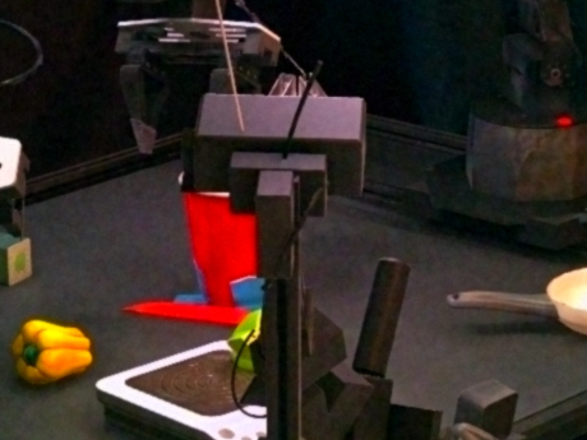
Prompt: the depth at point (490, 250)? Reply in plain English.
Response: Point (490, 250) appears at a camera distance of 2.84 m.

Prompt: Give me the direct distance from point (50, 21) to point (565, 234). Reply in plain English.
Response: Straight-line distance, point (50, 21) to point (565, 234): 0.57 m.

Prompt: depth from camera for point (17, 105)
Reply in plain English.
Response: Point (17, 105) appears at a camera distance of 2.98 m.

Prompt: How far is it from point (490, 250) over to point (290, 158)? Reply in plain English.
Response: Straight-line distance, point (490, 250) to point (290, 158): 1.10 m.

